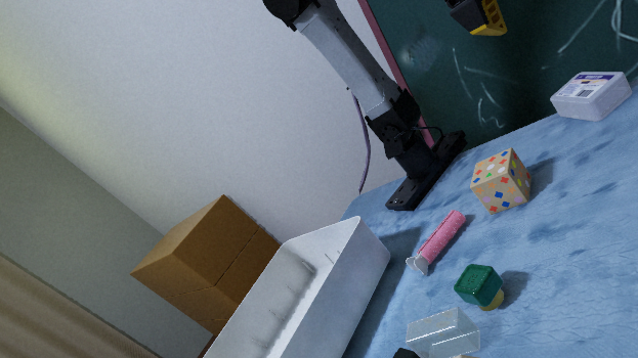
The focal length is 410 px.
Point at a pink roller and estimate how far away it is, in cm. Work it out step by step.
Location: (419, 263)
Edge pixels: (414, 269), (463, 214)
Size in the image = sqrt((463 - 414)**2 + (269 - 214)**2) = 74 px
Actual size ~ 10.6 cm
Depth = focal length * actual size / size in the image = 410 * 10.6 / 74 = 58.7 cm
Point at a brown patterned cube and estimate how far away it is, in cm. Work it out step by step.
Location: (505, 178)
Edge pixels: (475, 194), (528, 170)
Size in the image = sqrt((528 - 475)**2 + (194 - 170)**2) = 58 px
Actual size ~ 8.1 cm
Depth = focal length * actual size / size in the image = 410 * 8.1 / 58 = 57.3 cm
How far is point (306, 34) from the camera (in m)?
0.643
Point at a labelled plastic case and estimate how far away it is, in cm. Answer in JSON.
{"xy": [583, 104], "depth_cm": 55.5}
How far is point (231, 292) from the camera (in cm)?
208.3
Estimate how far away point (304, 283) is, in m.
0.833
